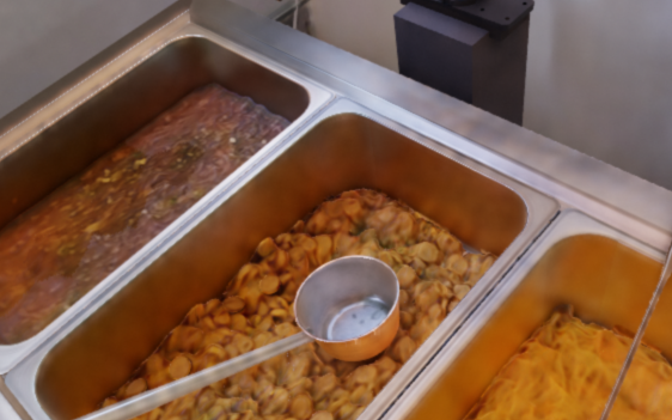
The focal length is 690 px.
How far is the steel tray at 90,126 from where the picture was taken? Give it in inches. 40.4 inches
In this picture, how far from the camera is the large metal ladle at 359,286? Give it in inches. 34.5 inches
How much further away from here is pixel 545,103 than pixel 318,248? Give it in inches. 19.0 inches
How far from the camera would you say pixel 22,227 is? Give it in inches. 39.0 inches
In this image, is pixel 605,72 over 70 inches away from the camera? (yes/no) no
